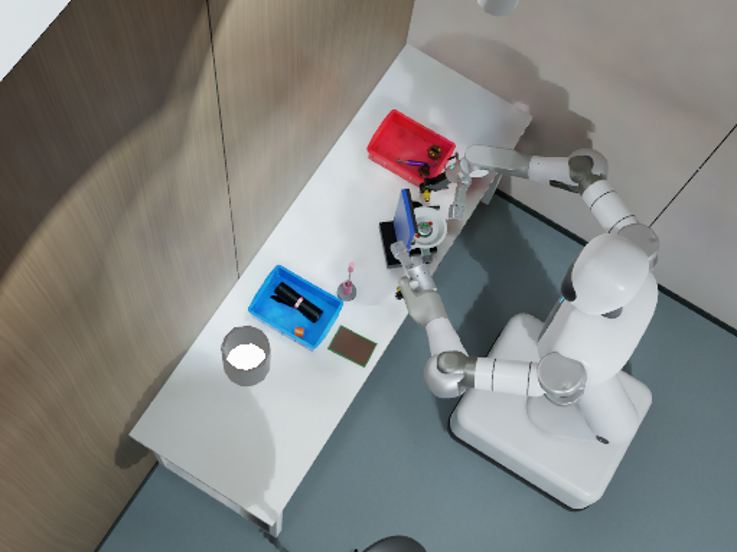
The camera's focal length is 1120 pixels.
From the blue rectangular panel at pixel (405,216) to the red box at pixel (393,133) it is 0.49 m.
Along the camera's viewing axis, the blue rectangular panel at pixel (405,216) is 3.33 m out.
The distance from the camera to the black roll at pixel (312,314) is 3.44 m.
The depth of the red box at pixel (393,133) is 3.72 m.
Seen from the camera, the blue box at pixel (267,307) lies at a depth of 3.48 m.
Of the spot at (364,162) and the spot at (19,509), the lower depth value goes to the spot at (19,509).
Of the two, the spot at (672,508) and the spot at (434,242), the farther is the spot at (672,508).
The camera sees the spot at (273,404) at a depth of 3.38 m.
